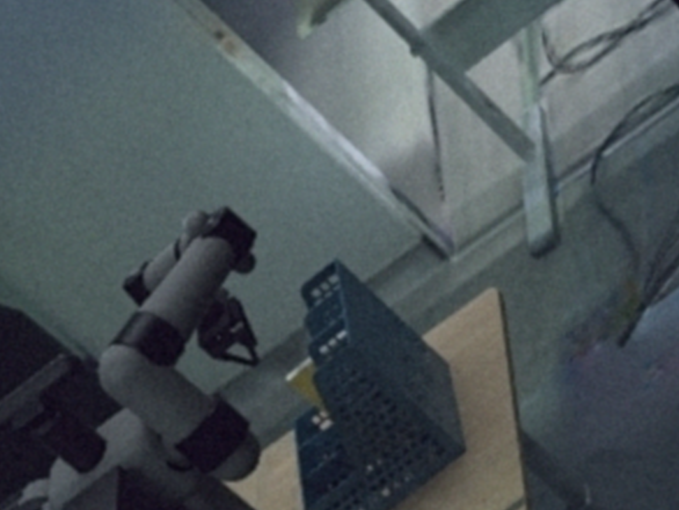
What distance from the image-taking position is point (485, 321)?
4456mm

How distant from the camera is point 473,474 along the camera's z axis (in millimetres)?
4189

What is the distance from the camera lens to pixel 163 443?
372.6 centimetres

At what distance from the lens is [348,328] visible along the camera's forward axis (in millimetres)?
4165

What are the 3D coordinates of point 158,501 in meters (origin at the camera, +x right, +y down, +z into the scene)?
(-0.246, 0.336, 3.756)

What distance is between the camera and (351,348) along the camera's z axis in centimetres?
412.7

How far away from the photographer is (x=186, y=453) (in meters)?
3.701

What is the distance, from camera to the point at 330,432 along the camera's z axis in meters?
4.406

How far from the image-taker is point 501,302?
447.3 cm

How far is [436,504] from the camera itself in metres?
4.207
